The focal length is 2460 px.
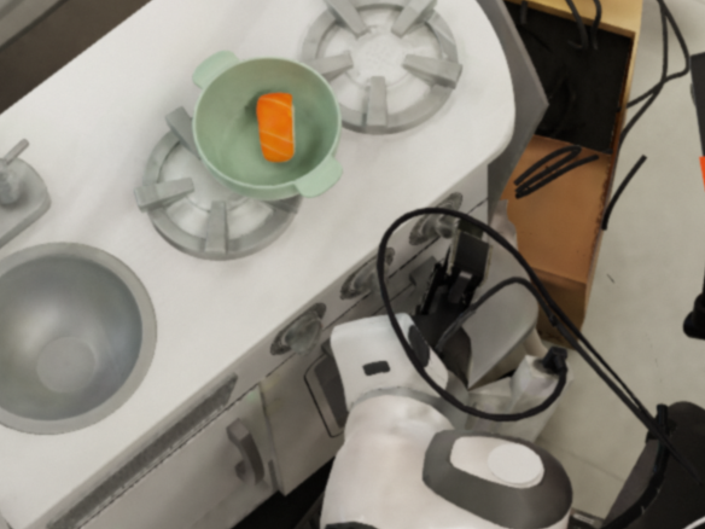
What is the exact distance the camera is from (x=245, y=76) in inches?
78.37

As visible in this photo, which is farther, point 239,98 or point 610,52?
point 610,52

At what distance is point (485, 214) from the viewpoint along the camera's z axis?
2125 mm

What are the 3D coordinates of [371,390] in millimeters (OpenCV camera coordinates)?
(14, 95, 1852)

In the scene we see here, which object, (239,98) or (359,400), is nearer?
(359,400)

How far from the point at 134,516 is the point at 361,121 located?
0.382m

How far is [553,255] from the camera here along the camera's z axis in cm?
257.7

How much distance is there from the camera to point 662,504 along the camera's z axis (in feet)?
6.722

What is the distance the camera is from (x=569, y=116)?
8.699 ft

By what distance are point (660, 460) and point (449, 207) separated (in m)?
0.322

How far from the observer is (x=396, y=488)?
1.770 metres

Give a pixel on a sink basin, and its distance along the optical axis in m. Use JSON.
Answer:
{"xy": [81, 361], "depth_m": 2.024}

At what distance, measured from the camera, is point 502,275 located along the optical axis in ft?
7.385

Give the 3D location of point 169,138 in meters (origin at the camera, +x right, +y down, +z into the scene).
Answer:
(-0.151, -0.104, 2.025)

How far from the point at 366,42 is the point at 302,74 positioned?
9.0 cm

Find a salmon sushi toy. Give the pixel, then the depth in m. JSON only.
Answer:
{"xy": [269, 122], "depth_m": 1.965}

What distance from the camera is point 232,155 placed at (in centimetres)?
199.1

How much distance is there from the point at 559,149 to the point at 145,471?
67.4cm

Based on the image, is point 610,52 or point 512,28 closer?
point 512,28
